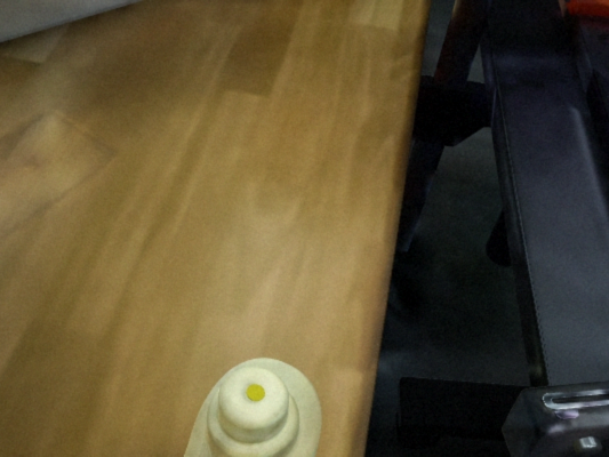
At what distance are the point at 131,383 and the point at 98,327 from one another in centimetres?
2.6

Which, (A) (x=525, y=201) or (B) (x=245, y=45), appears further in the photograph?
(B) (x=245, y=45)

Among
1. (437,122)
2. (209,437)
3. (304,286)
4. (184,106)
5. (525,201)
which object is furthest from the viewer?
(437,122)

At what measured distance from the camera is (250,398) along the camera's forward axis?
152mm

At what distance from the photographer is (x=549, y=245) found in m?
0.313

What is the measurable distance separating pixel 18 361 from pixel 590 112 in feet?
0.922

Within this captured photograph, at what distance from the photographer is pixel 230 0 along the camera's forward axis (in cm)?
41.6

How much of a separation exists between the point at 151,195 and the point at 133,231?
0.020 meters

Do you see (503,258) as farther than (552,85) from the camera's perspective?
Yes

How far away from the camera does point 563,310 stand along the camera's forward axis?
0.954 feet

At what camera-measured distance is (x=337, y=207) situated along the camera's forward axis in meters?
0.320

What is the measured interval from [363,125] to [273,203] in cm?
6.7

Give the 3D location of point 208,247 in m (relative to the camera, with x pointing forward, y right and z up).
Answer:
(0.300, -0.037, -0.007)

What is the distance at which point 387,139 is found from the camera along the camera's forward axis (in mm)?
351

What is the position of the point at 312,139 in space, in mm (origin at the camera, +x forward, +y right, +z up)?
(347, 4, 40)

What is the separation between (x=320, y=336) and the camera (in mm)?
277

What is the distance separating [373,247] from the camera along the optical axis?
30.7 centimetres

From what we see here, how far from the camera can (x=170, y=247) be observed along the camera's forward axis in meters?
0.299

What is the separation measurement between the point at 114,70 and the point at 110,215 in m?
0.094

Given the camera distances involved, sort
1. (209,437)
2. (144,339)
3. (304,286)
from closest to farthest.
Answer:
(209,437) → (144,339) → (304,286)

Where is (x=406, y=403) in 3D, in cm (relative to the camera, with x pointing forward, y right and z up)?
(96.4, 12.8, -22.1)

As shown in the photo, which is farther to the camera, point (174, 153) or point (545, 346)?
point (174, 153)
